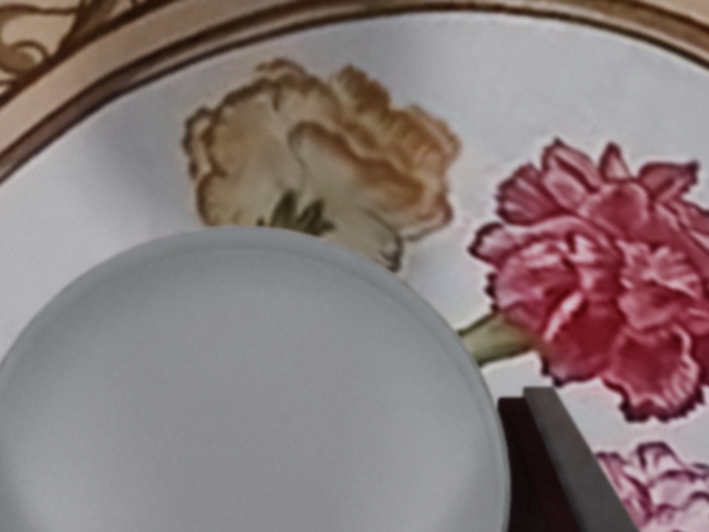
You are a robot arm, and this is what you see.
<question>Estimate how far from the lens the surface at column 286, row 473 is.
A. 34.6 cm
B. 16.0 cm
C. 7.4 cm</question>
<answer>B</answer>
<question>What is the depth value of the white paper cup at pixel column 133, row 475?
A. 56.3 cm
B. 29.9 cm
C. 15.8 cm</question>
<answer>C</answer>
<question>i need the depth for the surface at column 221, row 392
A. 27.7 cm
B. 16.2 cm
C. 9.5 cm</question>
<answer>B</answer>
